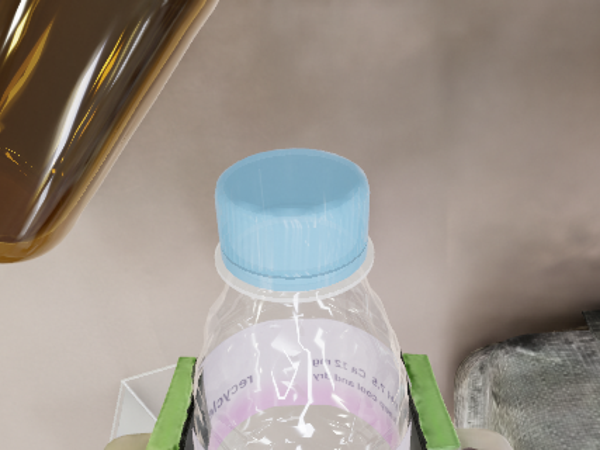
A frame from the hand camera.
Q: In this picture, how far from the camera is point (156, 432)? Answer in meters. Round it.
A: 0.12 meters
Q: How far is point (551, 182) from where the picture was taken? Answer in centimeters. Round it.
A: 20 centimeters
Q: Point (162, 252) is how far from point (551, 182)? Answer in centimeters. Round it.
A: 15 centimeters
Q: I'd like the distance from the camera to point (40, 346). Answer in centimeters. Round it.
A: 26 centimeters
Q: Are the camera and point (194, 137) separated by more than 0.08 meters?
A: yep
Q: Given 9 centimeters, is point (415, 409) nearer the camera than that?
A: nope
